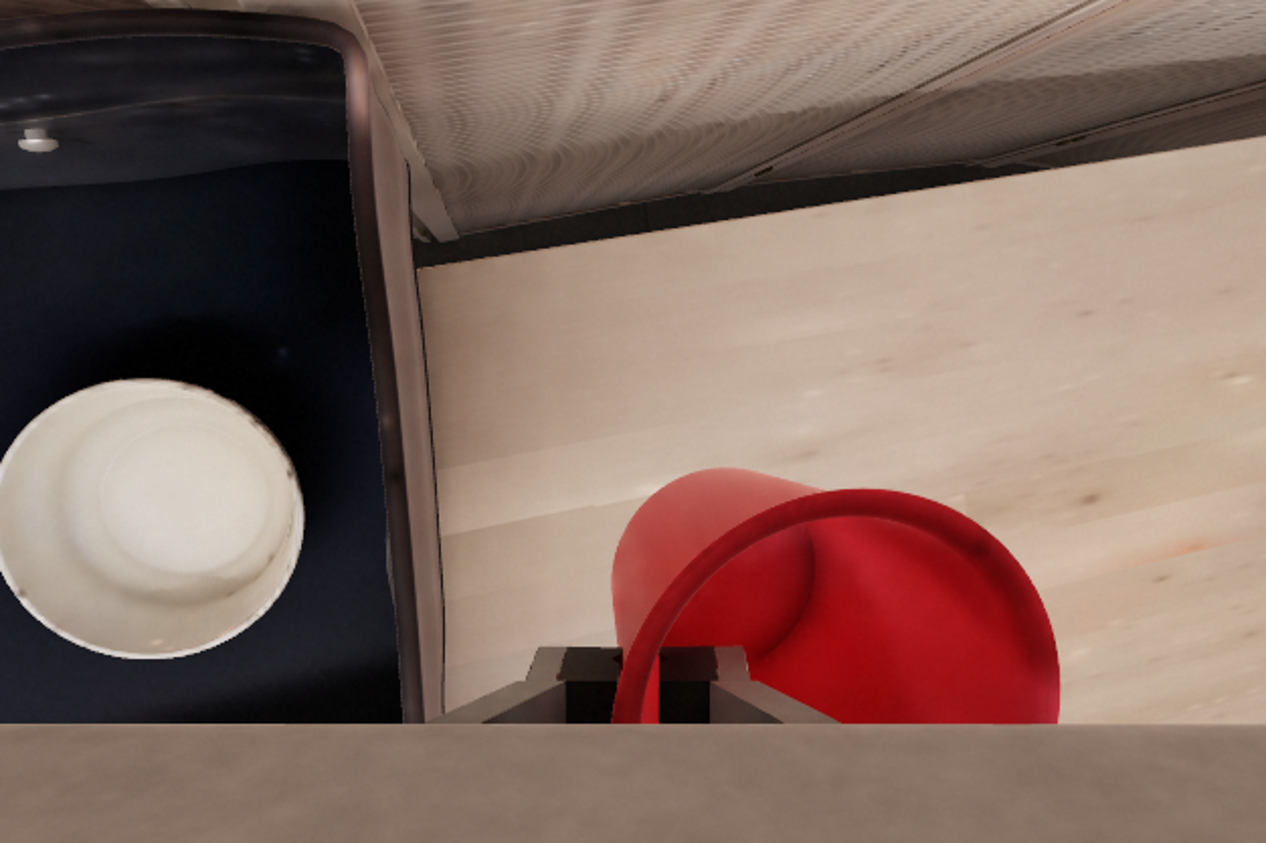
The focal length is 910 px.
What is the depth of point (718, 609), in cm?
22.3
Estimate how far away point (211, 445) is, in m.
0.398
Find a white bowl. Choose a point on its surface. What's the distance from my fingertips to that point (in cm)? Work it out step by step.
Where the fingertips would meet: pixel (642, 683), depth ≈ 16.2 cm
White bowl: pixel (154, 532), depth ≈ 39.7 cm
Ahead = object depth - fingertip depth = 39.7 - 16.2 = 23.5 cm
Right of the fingertips ≈ -22.0 cm
Down from the fingertips ≈ 0.5 cm
Distance = sqrt(ahead^2 + right^2 + down^2) = sqrt(23.5^2 + (-22.0)^2 + 0.5^2) = 32.2 cm
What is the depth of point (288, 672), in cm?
42.1
